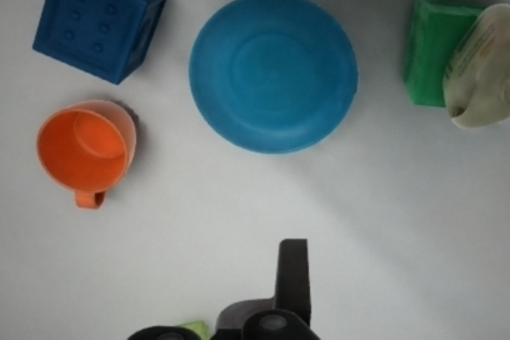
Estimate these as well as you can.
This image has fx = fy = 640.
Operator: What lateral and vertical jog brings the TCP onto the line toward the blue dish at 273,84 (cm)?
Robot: left by 4.7cm and up by 0.5cm
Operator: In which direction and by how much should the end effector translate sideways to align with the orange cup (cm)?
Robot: left by 17.4cm
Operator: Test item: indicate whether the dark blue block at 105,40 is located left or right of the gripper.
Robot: left
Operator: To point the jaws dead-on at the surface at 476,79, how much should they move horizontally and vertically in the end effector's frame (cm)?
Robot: right by 5.3cm and up by 2.1cm
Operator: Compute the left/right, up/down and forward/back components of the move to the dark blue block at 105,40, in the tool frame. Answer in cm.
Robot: left by 14.3cm, up by 3.1cm and forward by 22.1cm
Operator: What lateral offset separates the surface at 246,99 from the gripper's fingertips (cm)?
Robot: left by 6.3cm
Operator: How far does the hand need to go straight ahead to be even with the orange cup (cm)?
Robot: 26.8cm
